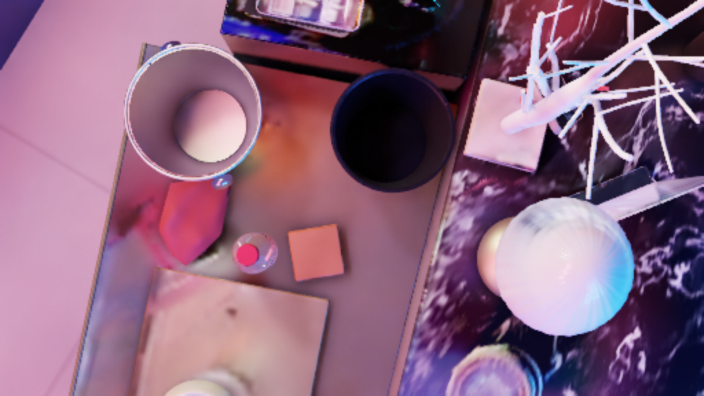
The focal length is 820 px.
Depth-wise, of the mushroom-shaped lamp at [547, 253] and the white tree ornament at [514, 131], the nearer is the mushroom-shaped lamp.
The distance between the lens and the black bucket at [409, 118] is one hundred thirty-three centimetres.
The distance from the camera to the chopping board at [219, 325] is one hundred thirty centimetres.
The straight-line distance between the point at [506, 384] and the red folded cloth at [187, 215] is fifty-six centimetres.
For the red folded cloth at [187, 215] versus the point at [615, 366], closer to the camera is the point at [615, 366].
In the real scene, the black bucket at [409, 118] and the mushroom-shaped lamp at [547, 253] are separated by fifty-eight centimetres, point to point.
The distance between the lens and the silver ice bucket at [176, 102] is one hundred thirty-one centimetres.
